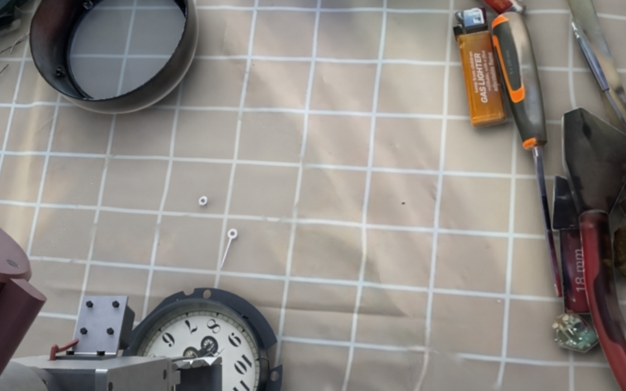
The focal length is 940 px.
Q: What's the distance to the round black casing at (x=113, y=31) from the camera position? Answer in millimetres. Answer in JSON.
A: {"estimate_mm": 780}
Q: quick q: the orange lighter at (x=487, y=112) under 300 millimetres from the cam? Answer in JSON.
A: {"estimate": false}
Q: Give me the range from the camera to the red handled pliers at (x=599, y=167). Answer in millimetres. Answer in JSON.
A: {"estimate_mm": 640}
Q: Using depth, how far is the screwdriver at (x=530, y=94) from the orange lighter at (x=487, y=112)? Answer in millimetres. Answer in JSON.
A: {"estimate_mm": 33}
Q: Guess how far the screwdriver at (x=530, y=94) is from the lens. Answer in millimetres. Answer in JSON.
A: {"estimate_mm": 662}
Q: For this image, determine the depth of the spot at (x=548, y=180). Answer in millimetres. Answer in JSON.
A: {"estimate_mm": 668}
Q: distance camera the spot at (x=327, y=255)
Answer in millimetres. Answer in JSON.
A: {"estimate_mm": 689}
